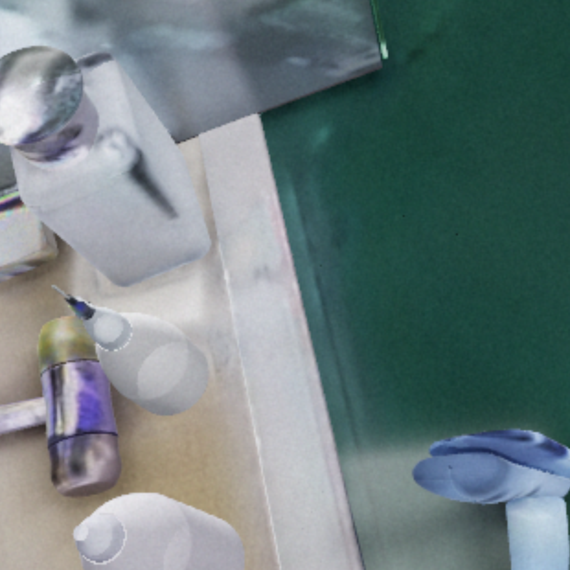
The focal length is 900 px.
**For this image, determine the depth of the white squeeze bottle at pixel (179, 567). Use millimeters. Digits only.**
321

**Looking at this photo, would you say the spot at pixel (497, 216) is nearer to the camera than the spot at pixel (39, 155)? Reply YES or NO.**
NO

**Is the camera more than 200 millimeters away from the hammer at pixel (72, 394)? Reply YES or NO.**
YES

**What's the camera's distance to the dispenser bottle at pixel (138, 217), in millimeters? Digits only.**
399

**So how far away from us is the spot at pixel (526, 534) in this picture, in millimeters? Digits only.**
337

**How far is the spot at pixel (26, 111) from me, looking through this camera, in millimeters? Digits only.**
341

